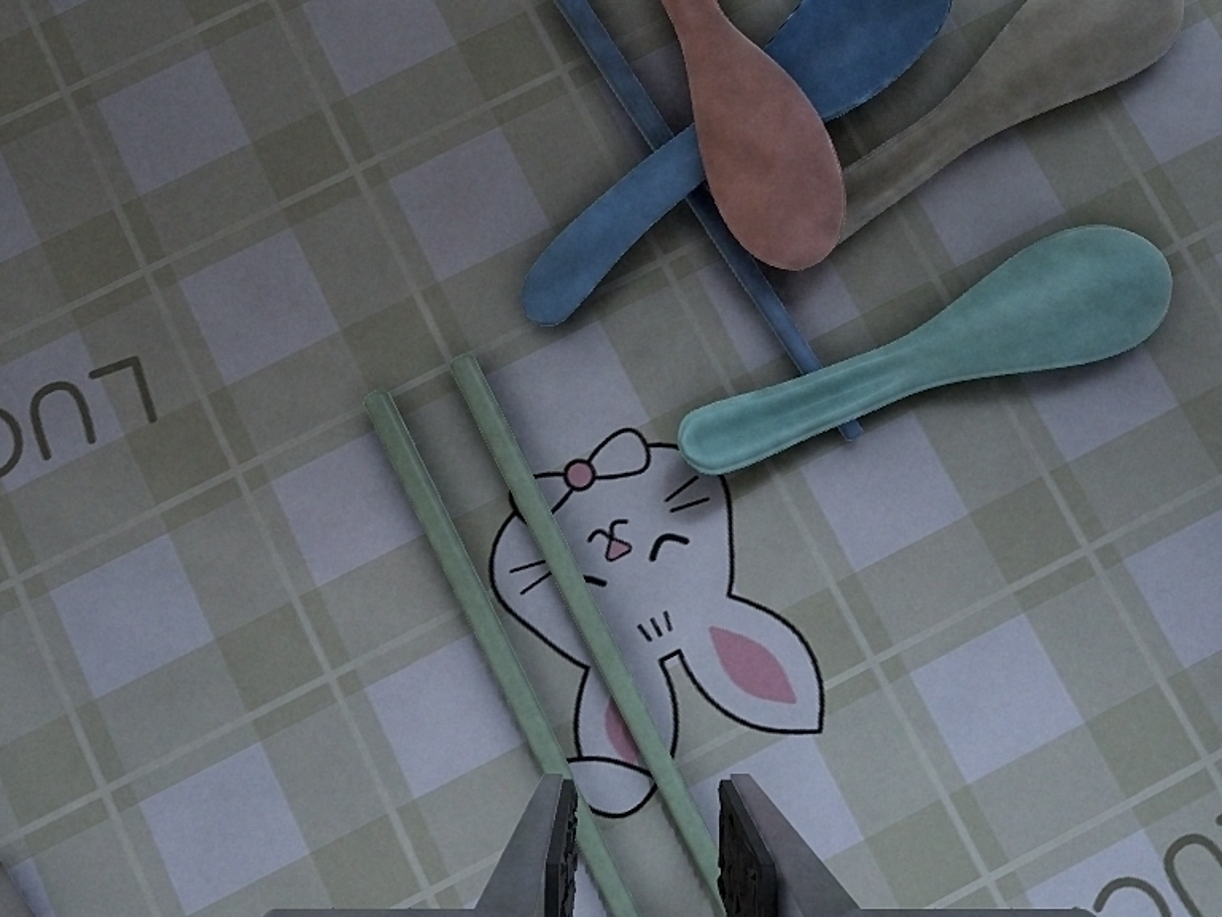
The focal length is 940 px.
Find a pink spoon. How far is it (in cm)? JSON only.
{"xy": [785, 155], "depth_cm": 23.7}
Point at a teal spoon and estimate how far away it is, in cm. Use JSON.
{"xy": [1105, 274], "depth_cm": 24.2}
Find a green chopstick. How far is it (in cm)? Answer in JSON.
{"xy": [495, 424], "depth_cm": 25.2}
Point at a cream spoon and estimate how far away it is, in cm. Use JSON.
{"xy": [998, 86], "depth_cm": 25.7}
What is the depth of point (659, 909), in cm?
24.3
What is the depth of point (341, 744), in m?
0.250
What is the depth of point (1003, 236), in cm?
26.4
